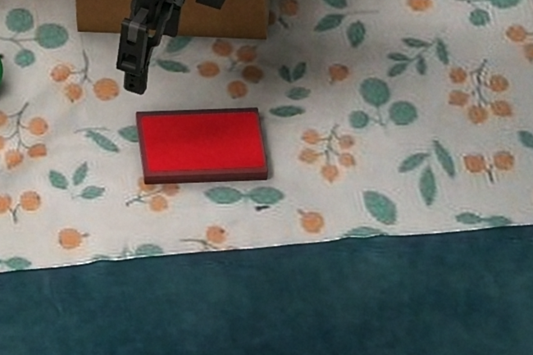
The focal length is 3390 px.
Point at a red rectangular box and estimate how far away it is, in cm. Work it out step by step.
Location: (194, 143)
Endpoints: (139, 148), (263, 143)
Span in the image = sqrt((263 - 139)**2 + (148 - 143)**2) = 124 px
Real span ~ 12.8 cm
Depth = focal length * real span / span in the image = 3390 * 12.8 / 124 = 349.9 cm
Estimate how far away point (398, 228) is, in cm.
344.7
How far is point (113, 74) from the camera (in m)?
3.540
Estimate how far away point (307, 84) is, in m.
3.544
